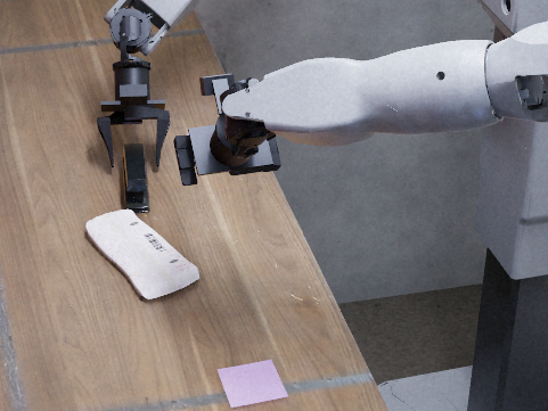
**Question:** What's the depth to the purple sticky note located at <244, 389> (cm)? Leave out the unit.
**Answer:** 194

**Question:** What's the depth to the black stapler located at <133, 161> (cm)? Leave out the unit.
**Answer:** 231

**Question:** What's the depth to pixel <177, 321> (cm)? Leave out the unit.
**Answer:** 207

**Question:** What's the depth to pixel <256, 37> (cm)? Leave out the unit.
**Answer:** 311

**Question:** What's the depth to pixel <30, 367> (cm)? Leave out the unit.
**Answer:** 198

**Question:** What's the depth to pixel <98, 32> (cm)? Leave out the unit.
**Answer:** 281

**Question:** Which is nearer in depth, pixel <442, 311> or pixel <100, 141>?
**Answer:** pixel <100, 141>

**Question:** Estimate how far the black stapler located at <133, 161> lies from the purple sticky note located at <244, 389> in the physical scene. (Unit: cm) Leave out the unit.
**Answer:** 52

